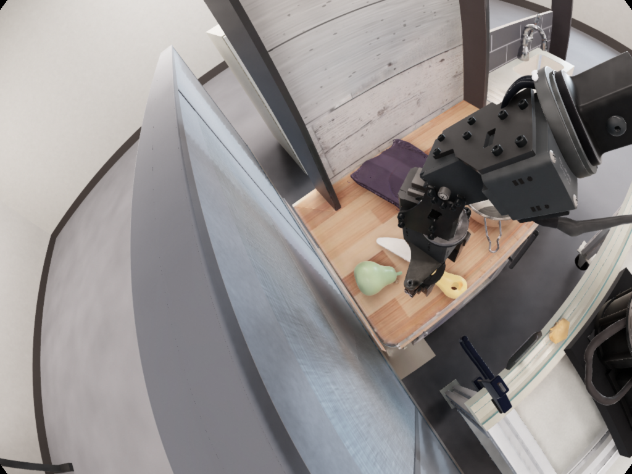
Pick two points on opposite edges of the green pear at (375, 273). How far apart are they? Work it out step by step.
True span ≈ 3.5 cm
Edges: (367, 261), (384, 286)
Span in the image = sqrt((384 - 367)^2 + (286 - 261)^2) = 30 px
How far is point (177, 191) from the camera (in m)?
0.163
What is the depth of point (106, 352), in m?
1.157
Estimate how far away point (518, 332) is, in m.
0.607
